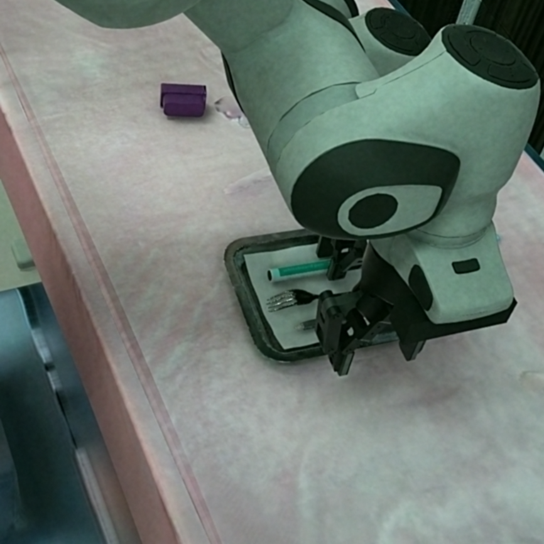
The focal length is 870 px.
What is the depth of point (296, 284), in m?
1.04
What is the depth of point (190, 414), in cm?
90.5
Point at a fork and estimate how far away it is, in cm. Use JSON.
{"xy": [298, 294], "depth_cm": 101.5}
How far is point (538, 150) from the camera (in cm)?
172.9
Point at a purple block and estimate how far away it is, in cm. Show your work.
Location: (190, 104)
Edge pixels: (160, 99), (205, 101)
Apparent size = sqrt((205 - 160)^2 + (101 - 99)^2) = 45 px
Actual size: about 6.4 cm
Distance = focal length * actual size / apparent size = 870 * 6.4 / 45 = 123.7 cm
